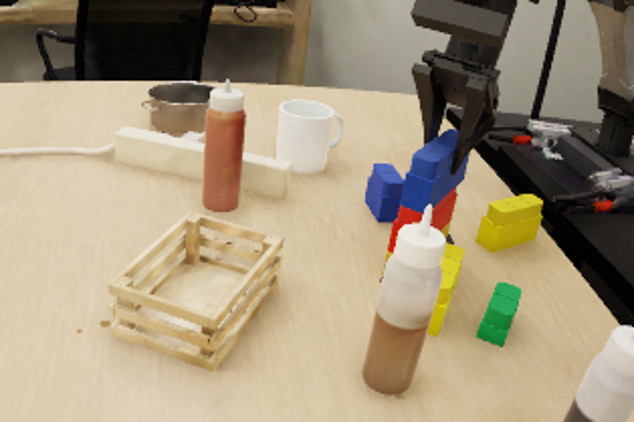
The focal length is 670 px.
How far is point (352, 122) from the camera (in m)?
1.152
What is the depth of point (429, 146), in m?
0.678
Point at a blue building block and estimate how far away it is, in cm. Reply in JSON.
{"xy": [423, 186], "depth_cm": 65.9}
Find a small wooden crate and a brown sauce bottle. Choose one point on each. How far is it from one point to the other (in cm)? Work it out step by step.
Small wooden crate: pixel (206, 330), depth: about 58.0 cm
Brown sauce bottle: pixel (402, 346), depth: about 55.3 cm
Gap in the image plane: about 16.7 cm
Depth gap = 58.0 - 55.3 = 2.7 cm
Total distance = sqrt(gap in the image plane^2 + depth gap^2) = sqrt(16.7^2 + 2.7^2) = 16.9 cm
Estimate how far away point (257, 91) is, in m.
1.249
